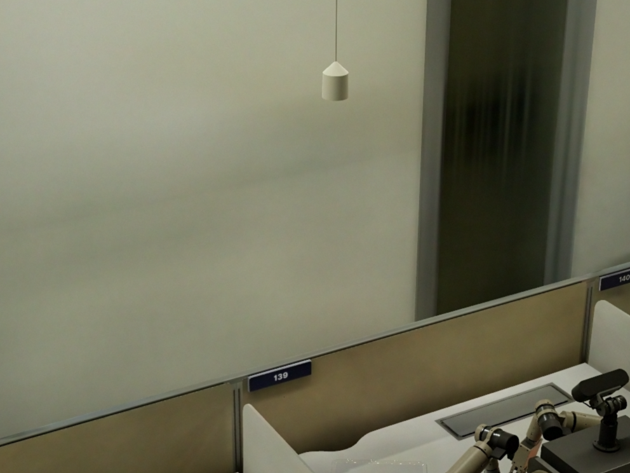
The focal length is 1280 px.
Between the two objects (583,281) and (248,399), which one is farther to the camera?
(583,281)

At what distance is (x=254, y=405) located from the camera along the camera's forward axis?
12.986 feet

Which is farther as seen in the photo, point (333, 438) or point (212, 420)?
point (333, 438)

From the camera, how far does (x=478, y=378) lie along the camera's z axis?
4418 millimetres

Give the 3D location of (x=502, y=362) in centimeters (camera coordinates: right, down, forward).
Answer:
(65.2, 43.7, 444.7)

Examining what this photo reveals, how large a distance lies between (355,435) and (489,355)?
0.56 metres

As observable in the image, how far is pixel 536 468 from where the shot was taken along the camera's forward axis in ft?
10.65

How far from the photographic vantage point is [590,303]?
179.87 inches

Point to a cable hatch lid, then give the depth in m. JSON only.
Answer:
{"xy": [495, 415], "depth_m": 4.301}

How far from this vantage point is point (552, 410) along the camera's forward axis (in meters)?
3.66

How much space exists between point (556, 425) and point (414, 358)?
72.3 centimetres

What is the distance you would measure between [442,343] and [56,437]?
1.34 meters

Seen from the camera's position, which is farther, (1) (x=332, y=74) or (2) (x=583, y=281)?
(2) (x=583, y=281)

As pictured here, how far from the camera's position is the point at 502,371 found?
446.7cm

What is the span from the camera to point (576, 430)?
12.016 feet

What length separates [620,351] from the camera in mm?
4447

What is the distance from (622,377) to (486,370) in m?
1.19

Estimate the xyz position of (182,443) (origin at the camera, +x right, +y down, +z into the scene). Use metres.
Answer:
(-0.402, 0.627, 3.870)
